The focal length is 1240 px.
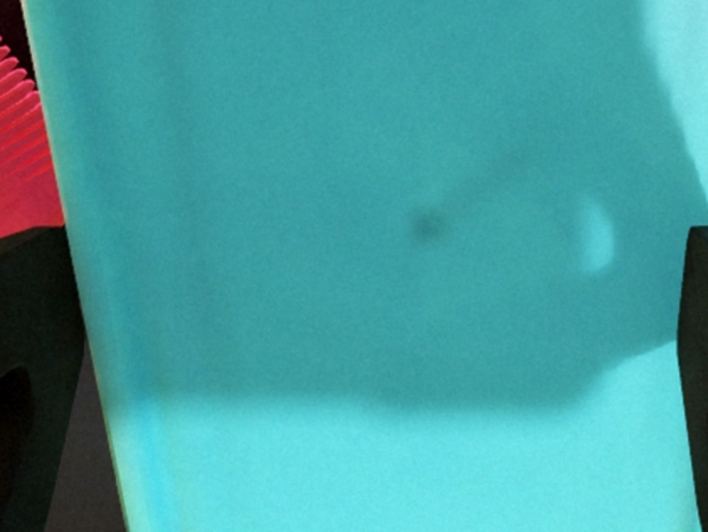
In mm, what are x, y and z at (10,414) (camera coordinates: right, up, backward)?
(-29, -13, -110)

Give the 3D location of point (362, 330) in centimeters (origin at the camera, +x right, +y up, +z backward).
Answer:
(0.1, -0.6, -12.3)

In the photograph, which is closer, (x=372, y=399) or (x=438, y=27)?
(x=438, y=27)

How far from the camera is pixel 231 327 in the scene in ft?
0.408

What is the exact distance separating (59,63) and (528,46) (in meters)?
0.040

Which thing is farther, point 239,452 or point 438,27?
point 239,452

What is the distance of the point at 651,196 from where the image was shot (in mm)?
113

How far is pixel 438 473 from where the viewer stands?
13.4 cm

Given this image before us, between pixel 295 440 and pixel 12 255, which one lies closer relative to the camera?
pixel 12 255

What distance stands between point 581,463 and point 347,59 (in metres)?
0.052

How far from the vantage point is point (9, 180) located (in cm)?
15.4

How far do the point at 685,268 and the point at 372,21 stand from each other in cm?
3.8

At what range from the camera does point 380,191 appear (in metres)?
0.114

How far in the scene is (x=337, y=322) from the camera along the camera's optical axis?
0.404 feet

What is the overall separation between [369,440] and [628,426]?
0.089ft

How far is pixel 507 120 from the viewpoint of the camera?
4.30 inches

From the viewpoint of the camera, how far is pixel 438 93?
0.108 m

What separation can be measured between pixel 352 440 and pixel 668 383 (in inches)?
1.31

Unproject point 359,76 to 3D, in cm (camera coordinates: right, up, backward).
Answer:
(0.0, 1.6, -10.8)

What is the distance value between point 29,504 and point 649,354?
6.0cm

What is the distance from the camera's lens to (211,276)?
0.397 ft
